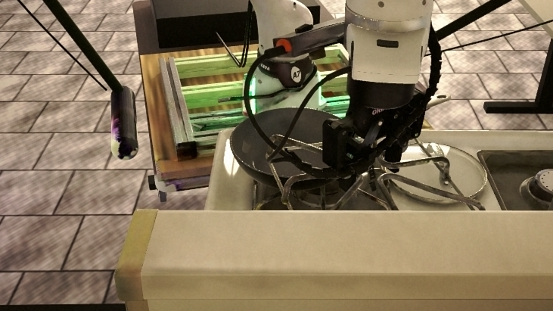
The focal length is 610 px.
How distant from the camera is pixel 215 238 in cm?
48.9

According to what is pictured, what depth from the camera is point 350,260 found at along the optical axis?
46.7 centimetres

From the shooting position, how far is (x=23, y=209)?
7.875ft

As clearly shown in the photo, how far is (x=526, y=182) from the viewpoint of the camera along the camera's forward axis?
1.03 metres

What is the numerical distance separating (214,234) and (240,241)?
0.90 inches

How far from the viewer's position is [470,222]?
19.78 inches

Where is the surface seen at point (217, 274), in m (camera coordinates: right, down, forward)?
(-0.044, 0.089, 0.457)

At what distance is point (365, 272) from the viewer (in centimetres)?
45.6

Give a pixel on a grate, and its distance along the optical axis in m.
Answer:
(385,193), 0.693 m

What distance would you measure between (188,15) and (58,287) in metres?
1.01

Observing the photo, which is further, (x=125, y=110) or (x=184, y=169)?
(x=125, y=110)

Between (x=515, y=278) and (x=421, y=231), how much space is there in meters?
0.08

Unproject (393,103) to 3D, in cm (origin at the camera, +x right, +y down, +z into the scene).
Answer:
(12.3, -5.5, 64.5)

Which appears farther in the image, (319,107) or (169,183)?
(319,107)

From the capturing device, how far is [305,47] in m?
0.66

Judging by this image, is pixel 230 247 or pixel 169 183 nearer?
pixel 230 247

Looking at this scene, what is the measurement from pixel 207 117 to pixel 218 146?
0.25 metres

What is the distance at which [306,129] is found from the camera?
3.472ft
